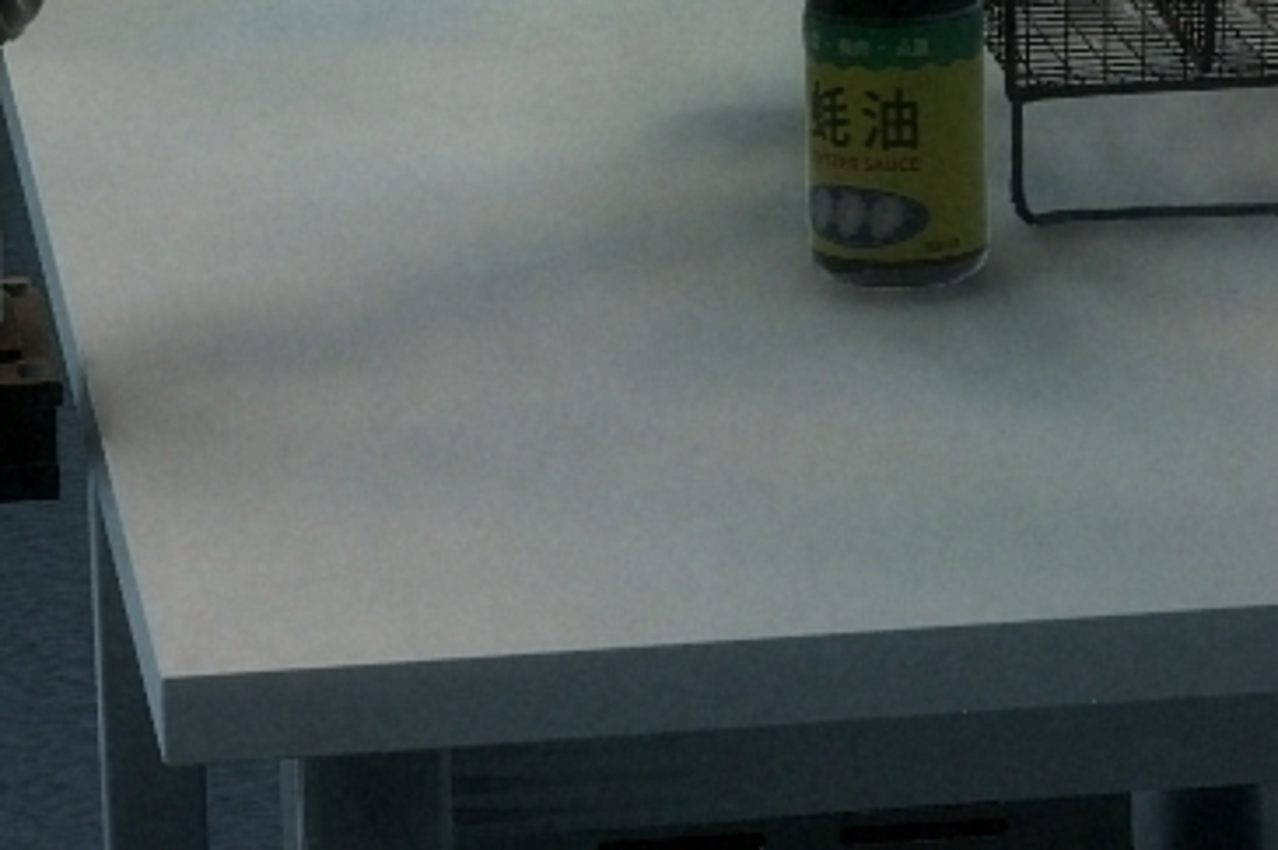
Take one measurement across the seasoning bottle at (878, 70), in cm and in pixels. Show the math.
True span: about 5.5 cm
Edge pixels: (805, 73), (983, 68)
Span in pixels = sqrt((983 - 805)^2 + (73 - 68)^2) = 178 px
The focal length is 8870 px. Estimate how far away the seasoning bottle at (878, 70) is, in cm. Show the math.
Depth = focal length * true span / span in pixels = 8870 * 5.5 / 178 = 274.1 cm
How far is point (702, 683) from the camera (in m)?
2.36
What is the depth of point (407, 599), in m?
2.41
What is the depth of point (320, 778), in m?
2.40
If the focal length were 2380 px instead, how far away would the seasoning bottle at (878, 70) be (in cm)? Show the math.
Depth = focal length * true span / span in pixels = 2380 * 5.5 / 178 = 73.5 cm
